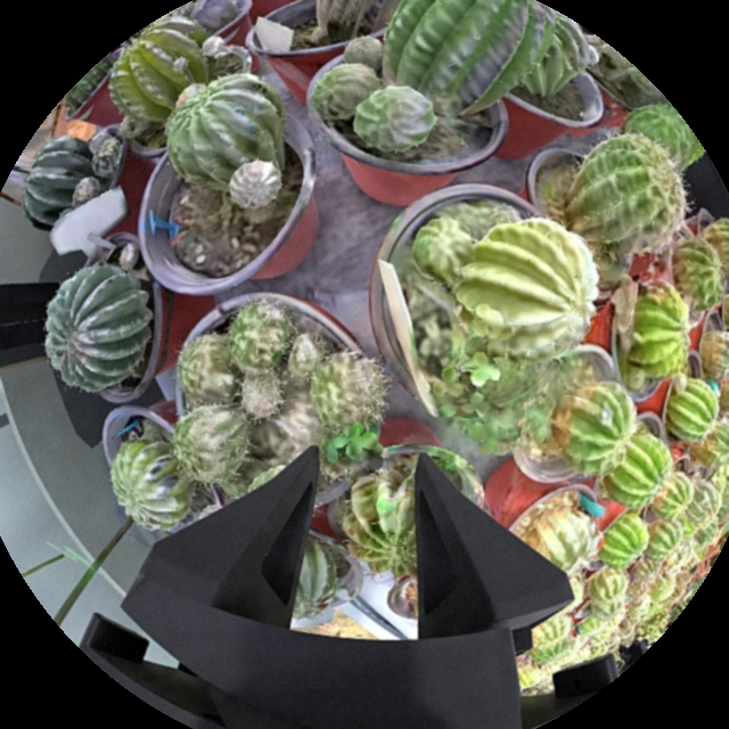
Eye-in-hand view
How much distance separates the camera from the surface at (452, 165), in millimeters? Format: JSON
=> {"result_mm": 108}
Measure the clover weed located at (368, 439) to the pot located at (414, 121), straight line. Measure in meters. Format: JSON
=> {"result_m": 0.129}
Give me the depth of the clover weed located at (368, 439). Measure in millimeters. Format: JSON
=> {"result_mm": 99}
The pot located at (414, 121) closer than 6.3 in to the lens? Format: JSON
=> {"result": true}
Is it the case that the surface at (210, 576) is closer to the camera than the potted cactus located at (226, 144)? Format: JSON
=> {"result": true}
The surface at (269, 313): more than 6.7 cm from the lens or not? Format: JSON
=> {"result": true}
